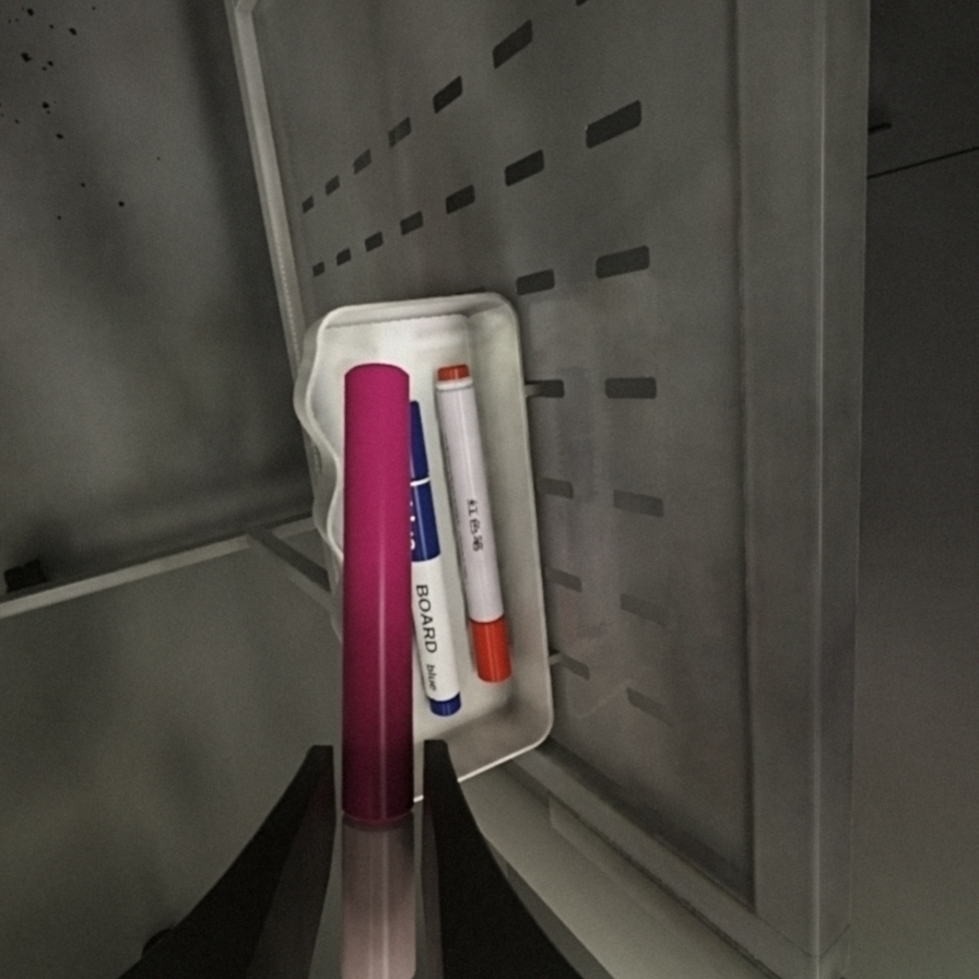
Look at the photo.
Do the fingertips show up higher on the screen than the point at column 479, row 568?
No.
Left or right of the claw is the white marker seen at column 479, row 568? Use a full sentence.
To center on the white marker seen at column 479, row 568, the arm must translate right.
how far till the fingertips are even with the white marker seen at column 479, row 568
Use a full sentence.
To be level with the white marker seen at column 479, row 568, the gripper must still advance 13.1 cm.
